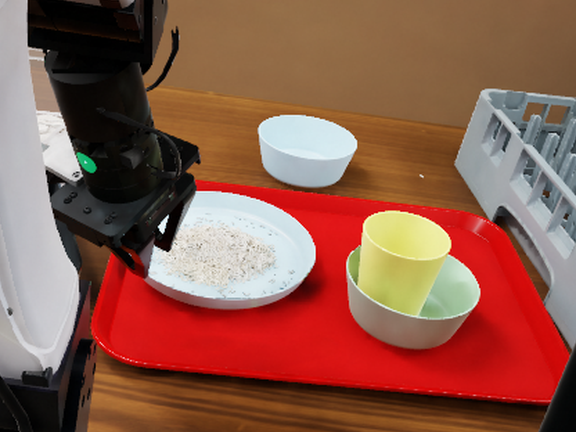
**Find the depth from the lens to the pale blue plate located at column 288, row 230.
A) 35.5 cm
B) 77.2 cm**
B)

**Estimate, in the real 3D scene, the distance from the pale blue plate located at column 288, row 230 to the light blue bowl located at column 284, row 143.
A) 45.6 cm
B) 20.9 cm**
B)

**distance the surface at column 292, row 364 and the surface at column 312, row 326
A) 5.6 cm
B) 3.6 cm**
A)

